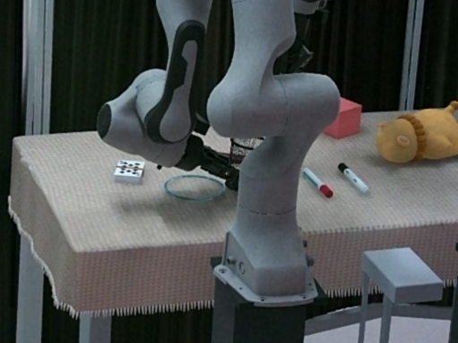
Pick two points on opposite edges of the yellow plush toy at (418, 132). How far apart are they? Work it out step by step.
Physical size ≈ 9.9 cm
Edges: (414, 113), (425, 157)
Size in the image = sqrt((425 - 414)^2 + (157 - 113)^2) = 45 px
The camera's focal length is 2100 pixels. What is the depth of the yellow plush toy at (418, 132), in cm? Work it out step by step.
Distance = focal length * physical size / size in the image = 2100 * 9.9 / 45 = 462.0 cm
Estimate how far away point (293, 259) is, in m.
3.853
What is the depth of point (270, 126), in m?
3.795
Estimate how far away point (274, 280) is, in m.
3.837
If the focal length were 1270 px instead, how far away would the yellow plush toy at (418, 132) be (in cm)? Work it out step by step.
Distance = focal length * physical size / size in the image = 1270 * 9.9 / 45 = 279.4 cm
